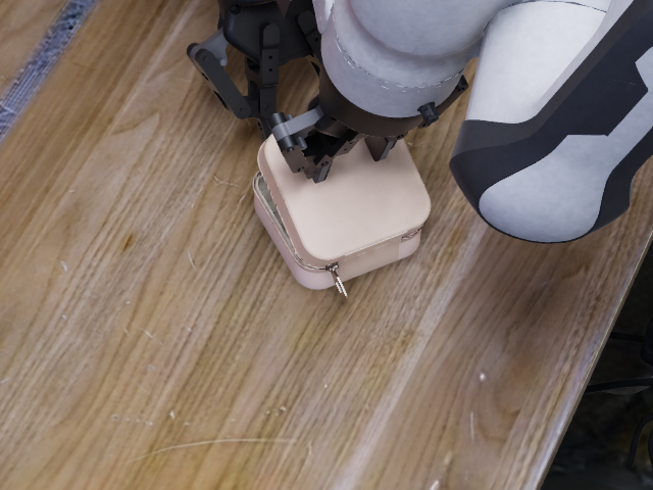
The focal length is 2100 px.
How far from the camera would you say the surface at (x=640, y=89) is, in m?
1.03
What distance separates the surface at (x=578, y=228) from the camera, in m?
1.14
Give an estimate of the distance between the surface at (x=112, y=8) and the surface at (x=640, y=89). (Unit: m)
0.68
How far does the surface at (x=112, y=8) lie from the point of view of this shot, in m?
1.62
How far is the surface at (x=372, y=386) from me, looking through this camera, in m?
1.42
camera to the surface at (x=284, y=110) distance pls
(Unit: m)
1.56
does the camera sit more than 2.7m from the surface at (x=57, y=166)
Nope
